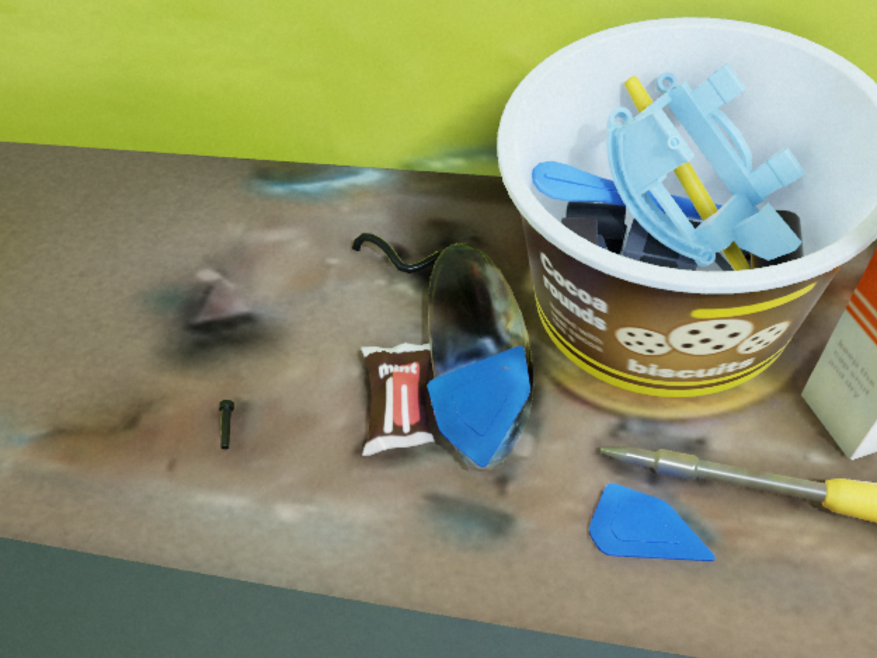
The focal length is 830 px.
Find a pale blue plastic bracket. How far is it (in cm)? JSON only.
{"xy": [654, 133], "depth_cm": 24.8}
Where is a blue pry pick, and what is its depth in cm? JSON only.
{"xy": [643, 529], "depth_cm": 23.5}
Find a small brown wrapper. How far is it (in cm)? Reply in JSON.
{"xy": [407, 393], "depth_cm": 26.5}
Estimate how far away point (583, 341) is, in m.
0.26
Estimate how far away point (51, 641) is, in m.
0.23
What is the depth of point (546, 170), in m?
0.26
